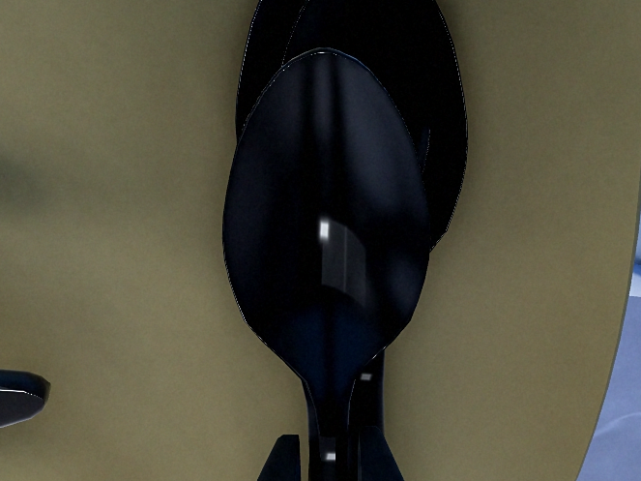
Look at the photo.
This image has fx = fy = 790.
Pixel [106, 428] and pixel [379, 63] differ in depth, and the closer of them is pixel [379, 63].
The z-distance from the camera to pixel [617, 308] is 13.7 cm.
The distance from the camera to pixel [349, 182] is 10.5 cm.
